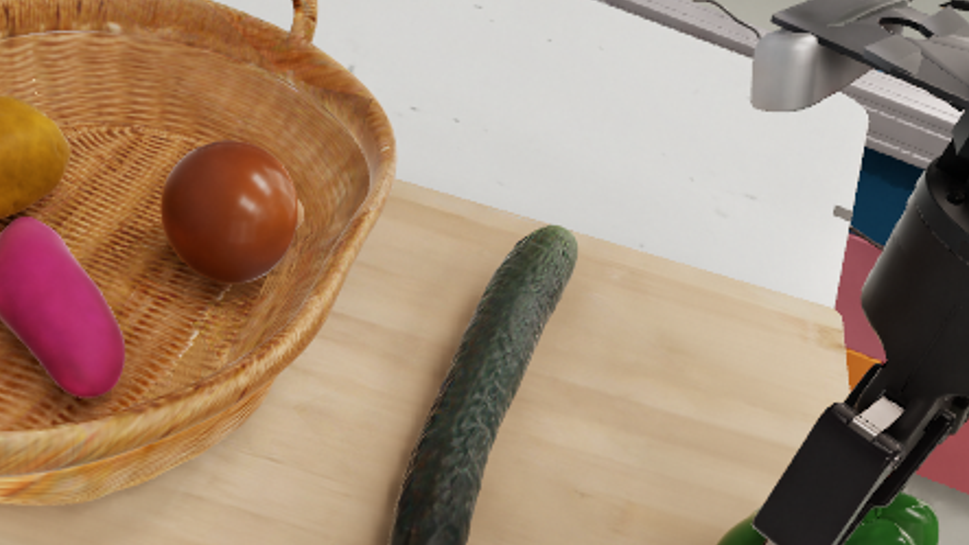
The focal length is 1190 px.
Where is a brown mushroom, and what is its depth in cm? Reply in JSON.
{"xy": [235, 224], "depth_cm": 57.6}
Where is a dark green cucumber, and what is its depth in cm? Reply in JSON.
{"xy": [453, 484], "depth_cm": 51.0}
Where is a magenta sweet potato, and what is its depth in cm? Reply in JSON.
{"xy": [86, 325], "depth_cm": 52.5}
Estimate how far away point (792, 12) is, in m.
0.40
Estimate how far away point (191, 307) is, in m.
0.59
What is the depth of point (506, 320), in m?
0.60
